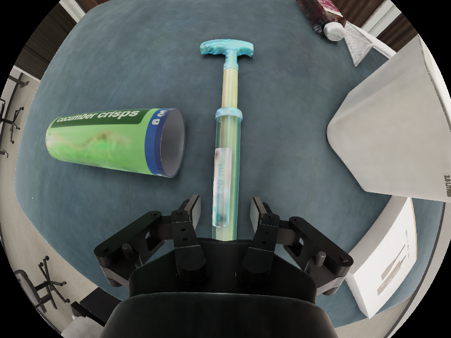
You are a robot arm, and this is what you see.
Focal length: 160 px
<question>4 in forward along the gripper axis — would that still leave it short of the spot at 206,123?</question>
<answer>Nope</answer>
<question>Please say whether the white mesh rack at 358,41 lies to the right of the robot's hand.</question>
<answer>Yep</answer>
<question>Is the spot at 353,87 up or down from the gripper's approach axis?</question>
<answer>up</answer>
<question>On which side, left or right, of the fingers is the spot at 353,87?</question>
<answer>right</answer>
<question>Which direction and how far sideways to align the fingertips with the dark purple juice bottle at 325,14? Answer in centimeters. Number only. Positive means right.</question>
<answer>17</answer>
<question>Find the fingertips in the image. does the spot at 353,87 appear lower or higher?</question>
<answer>Higher</answer>
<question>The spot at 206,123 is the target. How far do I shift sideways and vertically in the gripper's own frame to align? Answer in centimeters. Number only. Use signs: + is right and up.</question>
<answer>[-2, 8]</answer>
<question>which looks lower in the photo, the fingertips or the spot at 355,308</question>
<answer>The spot at 355,308</answer>
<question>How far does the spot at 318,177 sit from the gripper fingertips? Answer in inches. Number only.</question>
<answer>5</answer>
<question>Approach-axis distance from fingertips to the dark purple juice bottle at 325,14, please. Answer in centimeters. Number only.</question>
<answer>6</answer>
